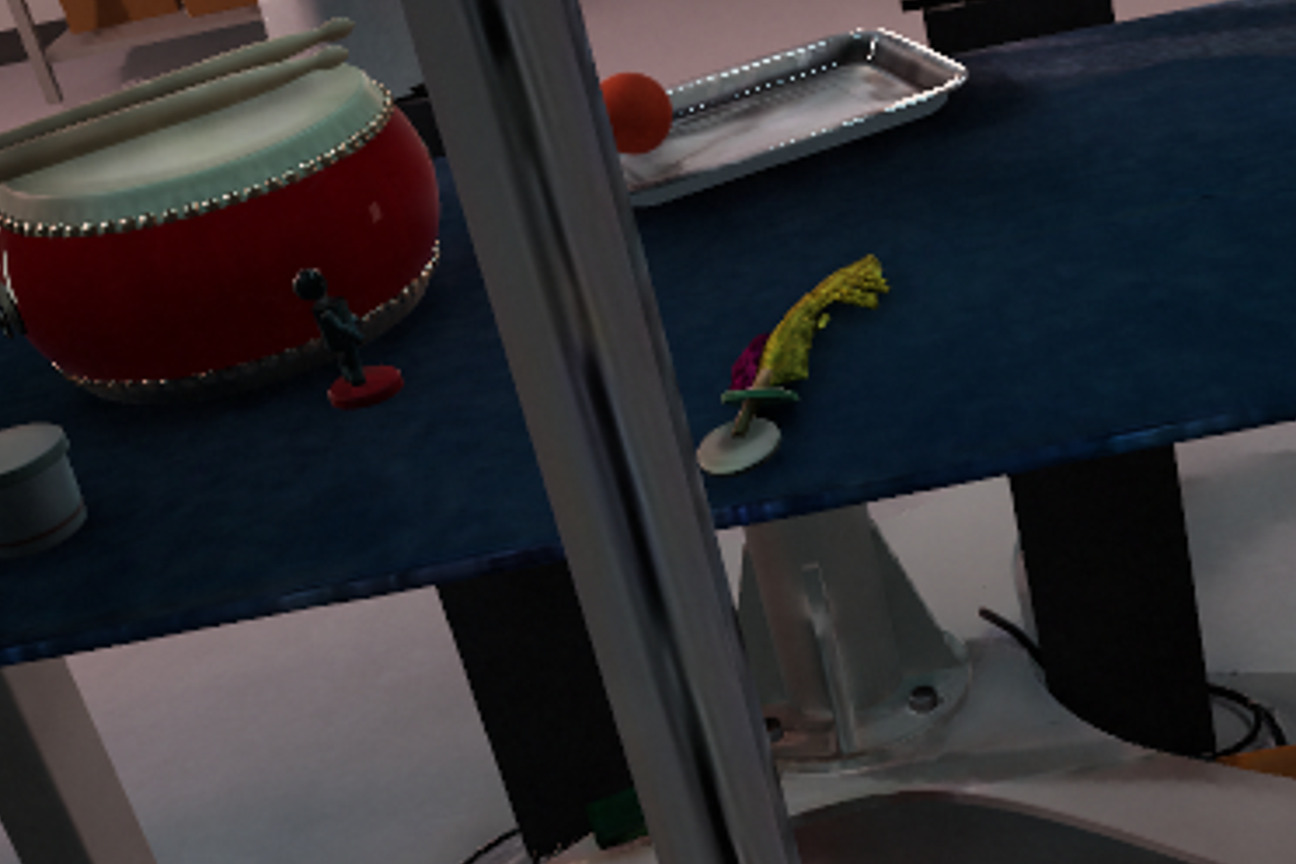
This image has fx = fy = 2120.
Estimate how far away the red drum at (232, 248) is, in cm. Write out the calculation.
Real span ≈ 24.8 cm
Opposite edges: (3, 331), (435, 176)
Span in the image = sqrt((435 - 3)^2 + (331 - 176)^2) = 459 px
Depth = focal length * real span / span in the image = 2120 * 24.8 / 459 = 114.5 cm
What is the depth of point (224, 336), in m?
1.13
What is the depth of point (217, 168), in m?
1.11
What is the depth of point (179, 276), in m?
1.11
